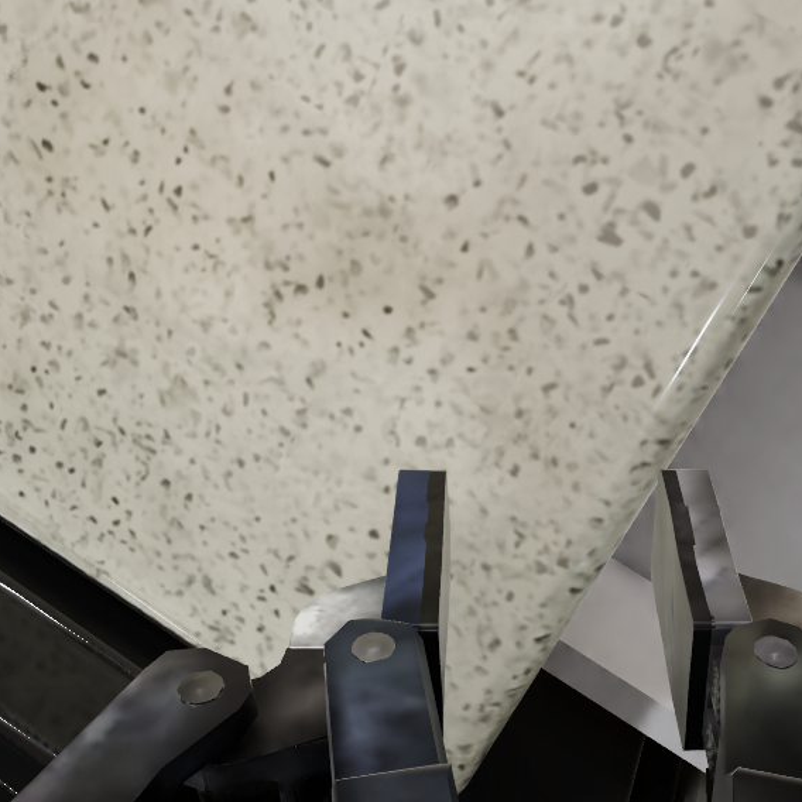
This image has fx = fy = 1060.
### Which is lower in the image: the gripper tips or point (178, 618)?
Point (178, 618) is lower in the image.

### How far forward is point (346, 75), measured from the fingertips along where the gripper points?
12.6 cm forward.

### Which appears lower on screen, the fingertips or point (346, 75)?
In the photo, the fingertips appear lower than point (346, 75).

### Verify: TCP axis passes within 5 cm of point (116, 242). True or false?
False

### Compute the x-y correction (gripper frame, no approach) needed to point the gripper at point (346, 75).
4.5 cm to the left and 4.1 cm up, roughly.

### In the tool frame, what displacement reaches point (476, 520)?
Using the gripper's own axes, the move from the fingertips to point (476, 520) is 1.4 cm to the left, 6.2 cm down and 8.5 cm forward.

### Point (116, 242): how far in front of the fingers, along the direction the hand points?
Roughly 13.2 cm.

